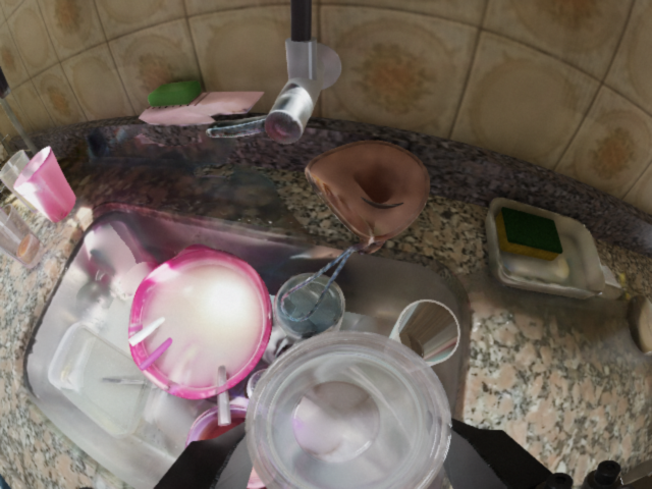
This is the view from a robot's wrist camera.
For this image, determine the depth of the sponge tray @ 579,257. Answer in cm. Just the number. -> 27.8
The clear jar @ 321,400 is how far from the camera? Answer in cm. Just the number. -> 18.9
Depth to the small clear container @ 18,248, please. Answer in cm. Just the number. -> 23.7
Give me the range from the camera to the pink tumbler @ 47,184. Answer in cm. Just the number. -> 27.0
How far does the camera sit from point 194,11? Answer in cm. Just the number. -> 21.3
